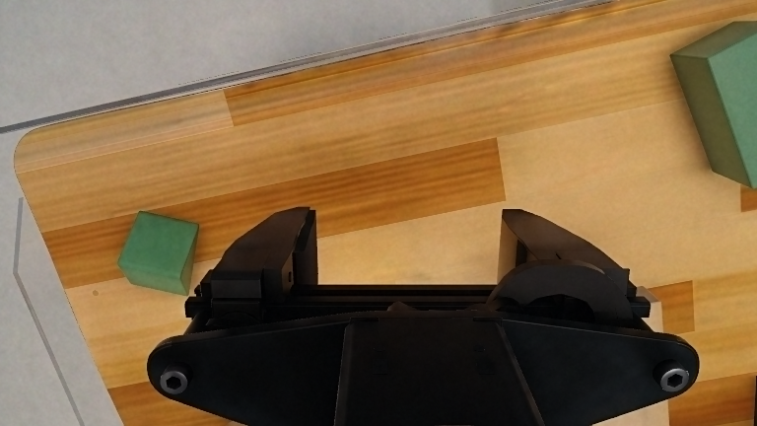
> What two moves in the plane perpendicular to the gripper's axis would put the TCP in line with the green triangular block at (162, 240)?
109 mm left, 32 mm down
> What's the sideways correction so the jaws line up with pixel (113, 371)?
148 mm left
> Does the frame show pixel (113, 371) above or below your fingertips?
below
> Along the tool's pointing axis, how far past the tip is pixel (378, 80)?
96 mm
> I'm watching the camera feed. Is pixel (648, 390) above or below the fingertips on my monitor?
below
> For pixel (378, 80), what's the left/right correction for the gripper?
9 mm left
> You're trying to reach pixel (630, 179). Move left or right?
right
